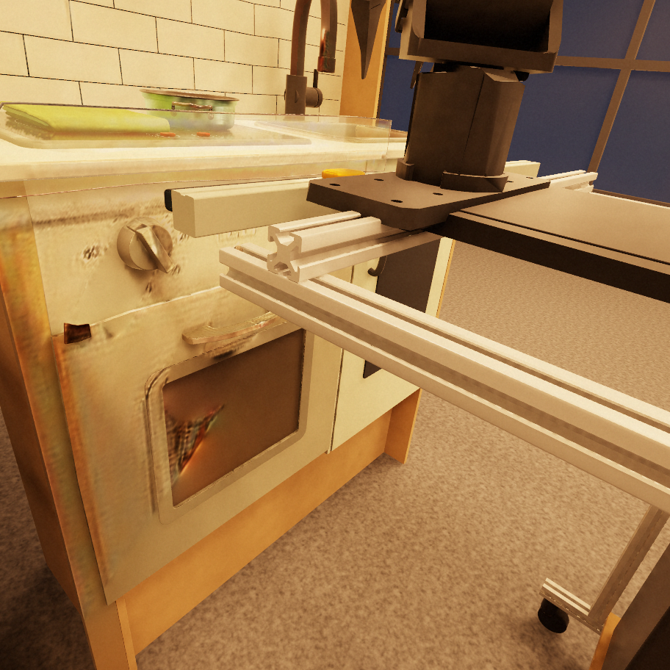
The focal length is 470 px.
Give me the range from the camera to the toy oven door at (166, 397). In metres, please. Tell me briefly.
Roughly 0.431 m.

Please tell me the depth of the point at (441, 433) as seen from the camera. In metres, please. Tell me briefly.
The point at (441, 433) sits about 1.109 m away.

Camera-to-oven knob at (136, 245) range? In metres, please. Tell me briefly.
I'd estimate 0.339 m.

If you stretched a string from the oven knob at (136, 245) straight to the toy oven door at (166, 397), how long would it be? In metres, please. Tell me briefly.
The distance is about 0.153 m.

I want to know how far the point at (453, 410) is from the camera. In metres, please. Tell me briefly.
Somewhere near 1.195 m.

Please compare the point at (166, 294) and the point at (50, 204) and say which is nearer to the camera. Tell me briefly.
It looks like the point at (50, 204) is nearer.

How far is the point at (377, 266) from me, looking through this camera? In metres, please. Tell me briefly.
0.599 m or so.

